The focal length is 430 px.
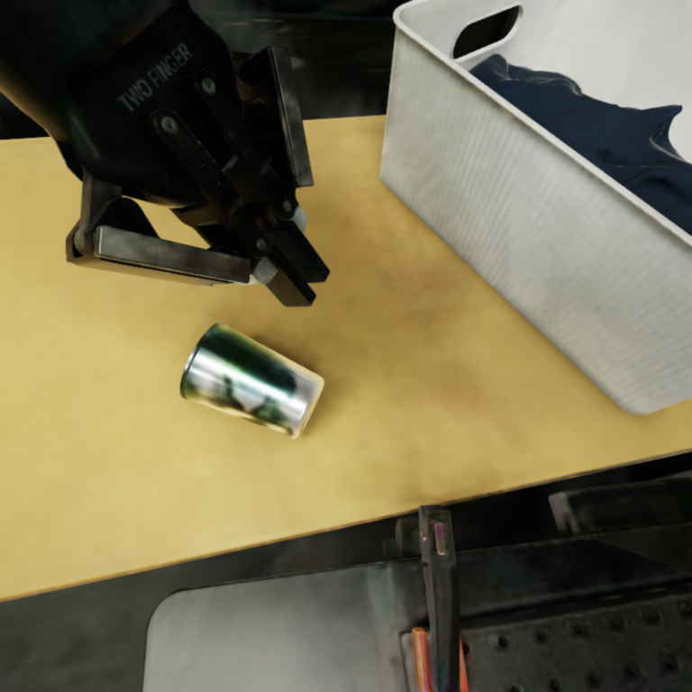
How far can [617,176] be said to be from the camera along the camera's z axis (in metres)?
0.354

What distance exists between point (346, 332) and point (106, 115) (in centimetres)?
27.1

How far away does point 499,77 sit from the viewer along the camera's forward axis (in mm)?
428

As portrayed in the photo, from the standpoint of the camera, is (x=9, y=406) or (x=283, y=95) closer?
(x=283, y=95)

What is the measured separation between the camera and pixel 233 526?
315mm

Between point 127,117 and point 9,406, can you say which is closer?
point 127,117

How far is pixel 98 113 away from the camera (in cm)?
14.3

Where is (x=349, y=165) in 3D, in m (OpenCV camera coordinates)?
(0.004, -0.208, 0.498)

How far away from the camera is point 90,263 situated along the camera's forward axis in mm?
154

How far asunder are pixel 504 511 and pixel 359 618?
2.929 ft

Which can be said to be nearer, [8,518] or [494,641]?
[494,641]

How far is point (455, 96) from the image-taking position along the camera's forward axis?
1.115 feet

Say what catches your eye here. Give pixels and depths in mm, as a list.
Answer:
- metallic cup (248, 388): 306 mm

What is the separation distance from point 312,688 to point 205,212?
0.920 feet

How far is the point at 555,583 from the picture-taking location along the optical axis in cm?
30.0

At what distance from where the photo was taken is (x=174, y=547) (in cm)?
30.6

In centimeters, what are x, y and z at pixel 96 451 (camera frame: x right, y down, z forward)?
(-19.1, 8.1, 33.2)

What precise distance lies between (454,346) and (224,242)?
0.844ft
